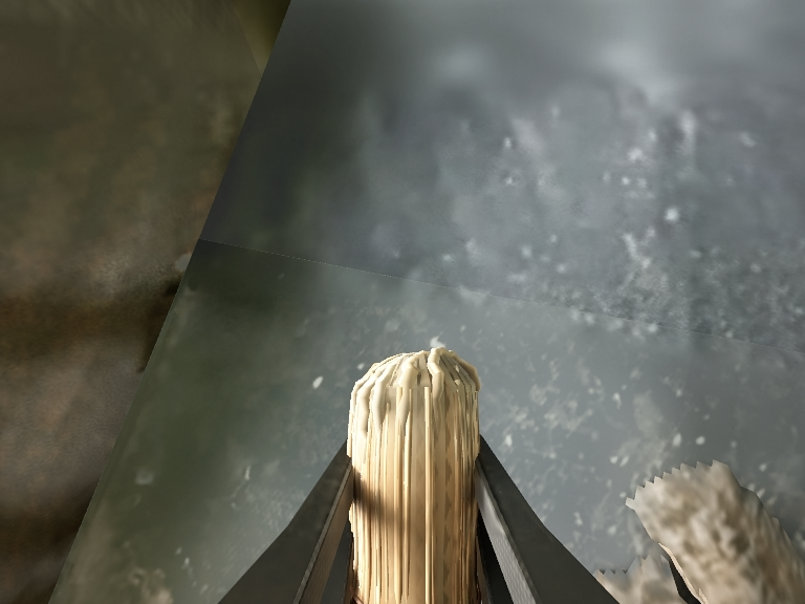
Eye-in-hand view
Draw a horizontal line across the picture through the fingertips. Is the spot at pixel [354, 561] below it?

yes

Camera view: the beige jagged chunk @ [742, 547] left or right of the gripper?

right

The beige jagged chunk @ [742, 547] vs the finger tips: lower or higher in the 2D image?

lower

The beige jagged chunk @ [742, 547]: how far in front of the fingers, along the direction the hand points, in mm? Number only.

11

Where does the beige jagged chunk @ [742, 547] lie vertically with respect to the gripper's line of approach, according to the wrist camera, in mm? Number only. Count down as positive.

86

